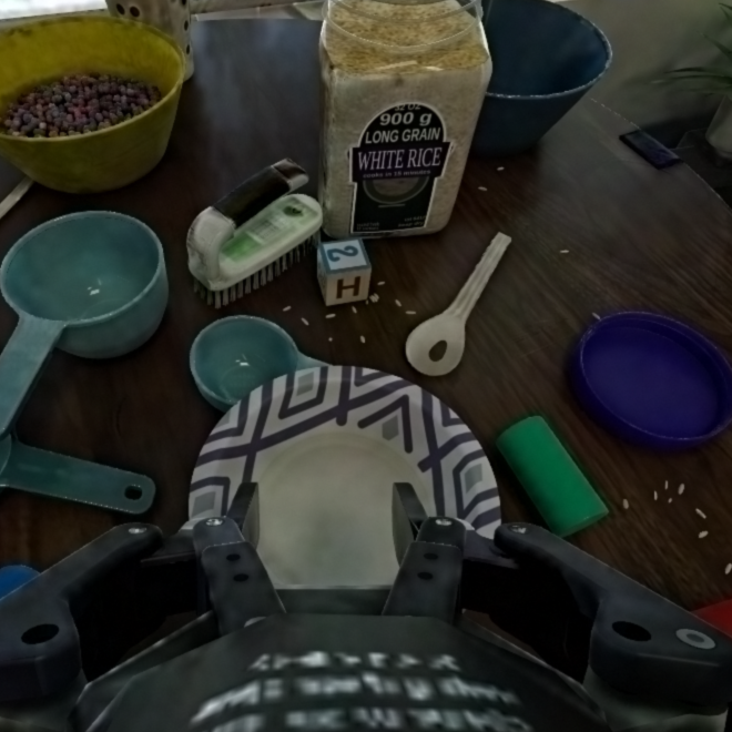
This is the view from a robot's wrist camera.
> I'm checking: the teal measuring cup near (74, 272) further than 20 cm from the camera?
Yes
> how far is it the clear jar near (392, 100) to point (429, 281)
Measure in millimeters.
Around 120 mm.
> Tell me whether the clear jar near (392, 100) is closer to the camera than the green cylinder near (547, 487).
No
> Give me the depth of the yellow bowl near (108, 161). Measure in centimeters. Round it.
39 cm.
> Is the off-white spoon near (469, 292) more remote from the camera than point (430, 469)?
Yes
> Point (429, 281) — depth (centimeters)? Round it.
Close to 40 cm.
